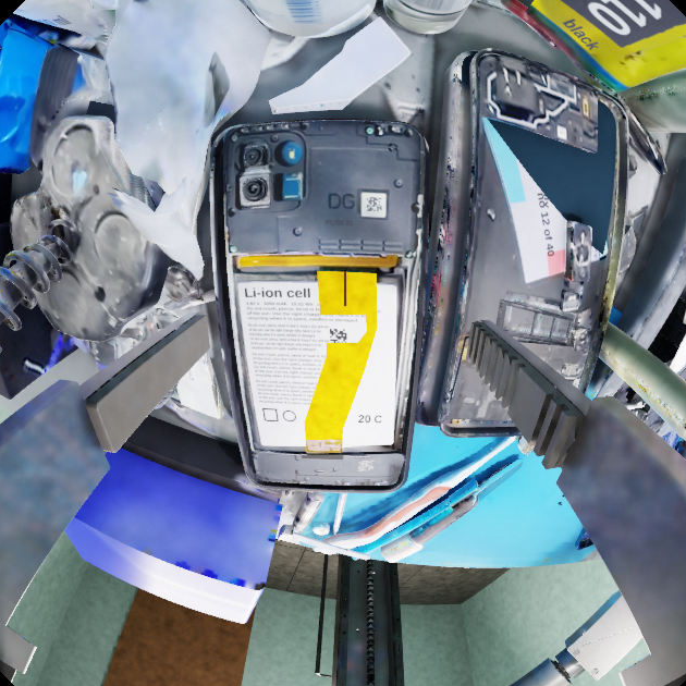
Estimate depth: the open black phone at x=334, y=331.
Depth: 5.0 in.
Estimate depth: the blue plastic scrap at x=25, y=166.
Depth: 3.1 in.
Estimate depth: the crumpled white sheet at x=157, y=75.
Depth: 2.5 in.
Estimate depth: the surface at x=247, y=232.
Depth: 4.4 in.
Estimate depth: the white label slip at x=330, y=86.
Depth: 3.7 in.
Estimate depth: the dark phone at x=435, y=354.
Depth: 5.2 in.
